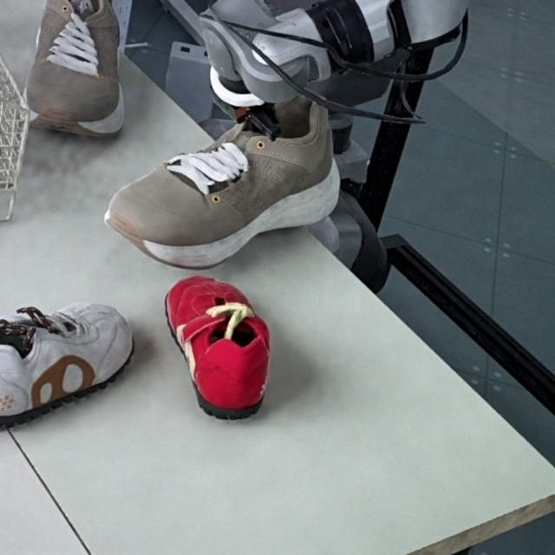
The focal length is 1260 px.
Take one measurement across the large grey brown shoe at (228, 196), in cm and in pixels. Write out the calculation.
True span ≈ 9.7 cm
Endpoints: (207, 147), (248, 240)
Span in pixels = √((248 - 207)² + (240 - 147)²) = 102 px
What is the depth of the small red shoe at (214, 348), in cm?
103.3
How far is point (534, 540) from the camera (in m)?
2.11
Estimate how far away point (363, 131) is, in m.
3.19
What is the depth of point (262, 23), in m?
1.05
